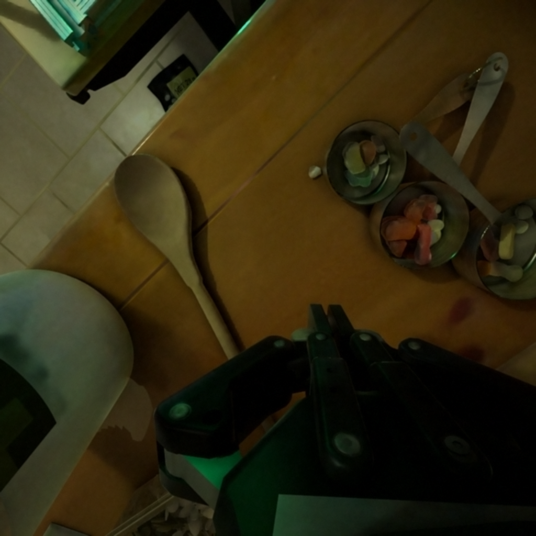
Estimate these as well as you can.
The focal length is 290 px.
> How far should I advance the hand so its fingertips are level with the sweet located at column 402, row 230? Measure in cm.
approx. 8.2 centimetres
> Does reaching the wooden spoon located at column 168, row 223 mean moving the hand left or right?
left
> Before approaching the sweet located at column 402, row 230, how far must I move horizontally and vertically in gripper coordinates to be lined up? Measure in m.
0.076 metres right, 0.040 metres up
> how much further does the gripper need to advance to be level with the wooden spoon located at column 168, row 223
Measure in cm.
approx. 9.5 centimetres
